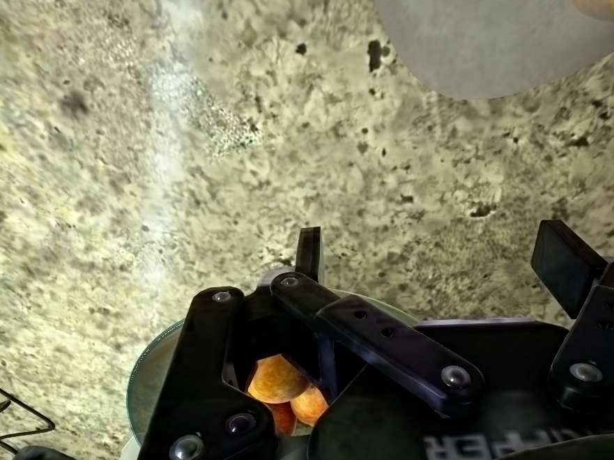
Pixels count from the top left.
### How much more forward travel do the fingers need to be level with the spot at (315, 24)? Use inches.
5.4 inches

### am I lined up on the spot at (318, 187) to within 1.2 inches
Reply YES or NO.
NO

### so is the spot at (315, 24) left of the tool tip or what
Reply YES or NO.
YES

